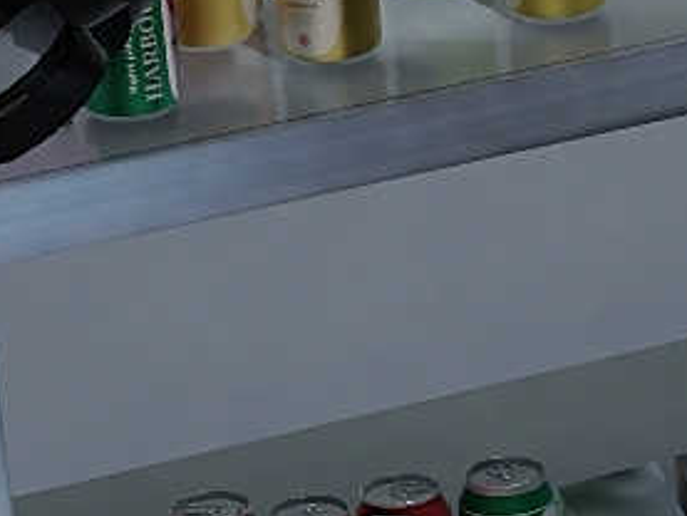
The Euclidean distance from the surface at (527, 11) to the surface at (155, 80) measures 0.27 metres.
The camera sees the surface at (58, 70) at a depth of 2.58 metres.
The vector from the surface at (189, 31) to the surface at (430, 514) has a length of 0.38 metres.
As for the surface at (43, 43) and the surface at (430, 514), the farther away is the surface at (430, 514).
